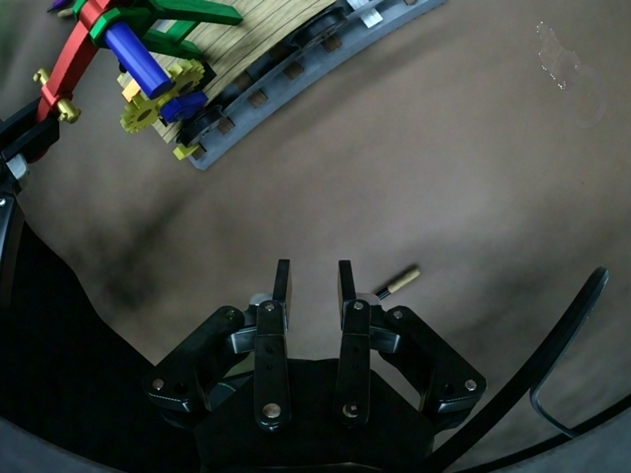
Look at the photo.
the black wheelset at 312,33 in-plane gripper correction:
0.2 centimeters left; 14.8 centimeters up
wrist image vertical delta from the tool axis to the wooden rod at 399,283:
11.4 centimeters down
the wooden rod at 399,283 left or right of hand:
right
